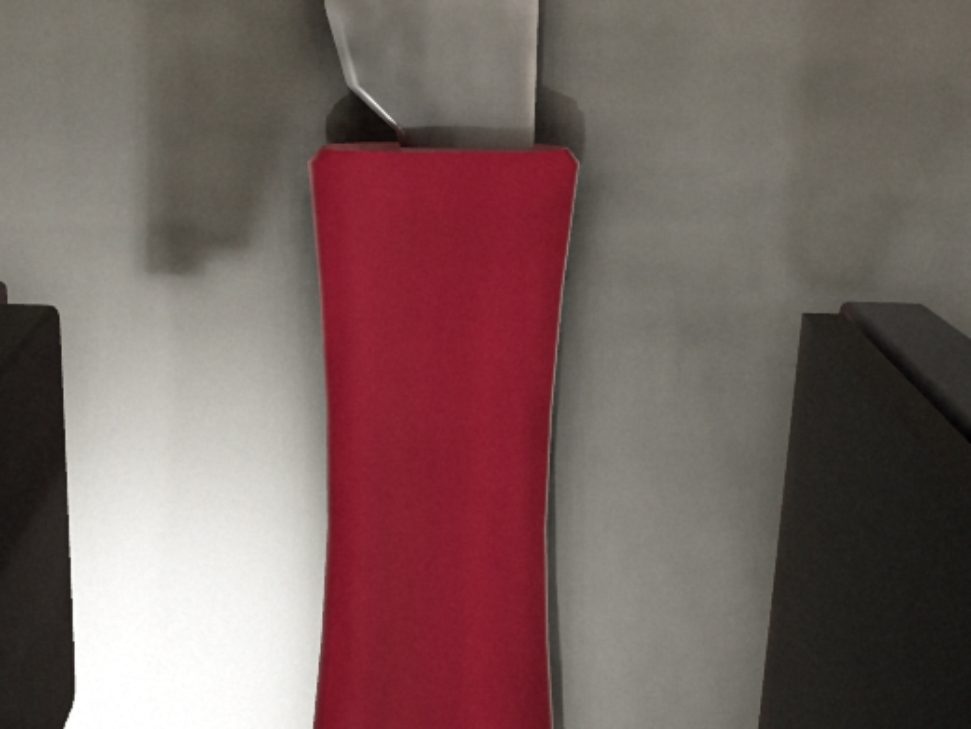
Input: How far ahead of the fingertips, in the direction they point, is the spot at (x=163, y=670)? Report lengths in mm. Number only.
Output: 27
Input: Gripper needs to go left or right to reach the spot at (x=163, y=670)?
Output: left
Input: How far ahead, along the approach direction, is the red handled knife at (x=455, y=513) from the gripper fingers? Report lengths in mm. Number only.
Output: 21
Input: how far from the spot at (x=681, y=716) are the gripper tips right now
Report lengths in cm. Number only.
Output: 4.5
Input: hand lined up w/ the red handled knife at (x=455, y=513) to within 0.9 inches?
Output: Yes
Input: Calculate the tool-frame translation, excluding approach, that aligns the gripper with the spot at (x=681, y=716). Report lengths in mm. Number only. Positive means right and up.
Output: [20, -29]
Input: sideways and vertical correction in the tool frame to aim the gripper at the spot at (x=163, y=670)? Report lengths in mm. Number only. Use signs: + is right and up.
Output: [-19, -26]
